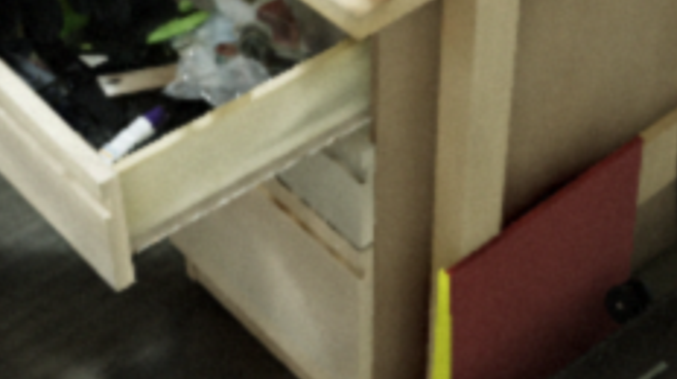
closest between the spot at (x=77, y=266) and the spot at (x=395, y=258) - the spot at (x=395, y=258)
distance from the open wooden drawer at pixel (x=65, y=170) to the spot at (x=436, y=249) - 0.46m
the open wooden drawer at pixel (x=65, y=170) depth value - 1.37m
